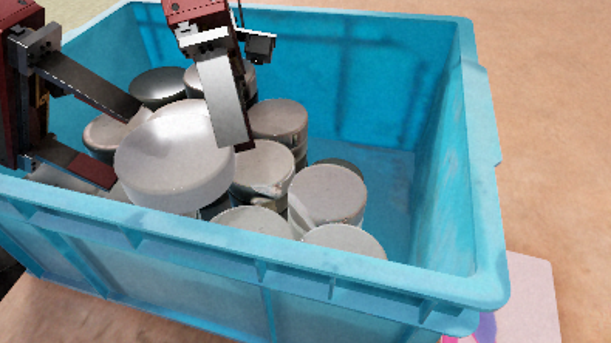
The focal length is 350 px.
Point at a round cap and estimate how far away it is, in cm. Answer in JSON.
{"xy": [313, 196], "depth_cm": 41.6}
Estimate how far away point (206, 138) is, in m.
0.35
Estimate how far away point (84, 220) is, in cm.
32.3
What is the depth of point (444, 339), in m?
0.41
